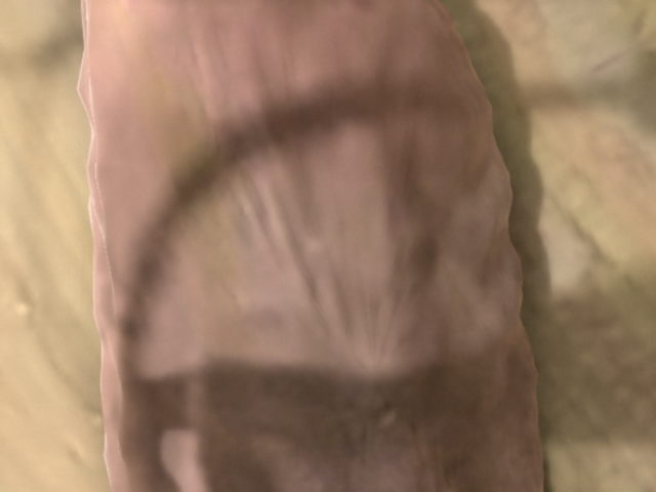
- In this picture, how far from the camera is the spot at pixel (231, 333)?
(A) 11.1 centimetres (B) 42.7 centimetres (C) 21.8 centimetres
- A
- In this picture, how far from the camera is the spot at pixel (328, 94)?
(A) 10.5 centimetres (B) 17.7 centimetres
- A
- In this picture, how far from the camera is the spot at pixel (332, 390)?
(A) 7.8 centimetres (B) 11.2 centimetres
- B
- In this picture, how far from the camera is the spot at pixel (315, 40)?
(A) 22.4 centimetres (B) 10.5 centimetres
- B
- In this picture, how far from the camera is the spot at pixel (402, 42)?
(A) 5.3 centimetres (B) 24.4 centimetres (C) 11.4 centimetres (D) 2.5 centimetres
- C
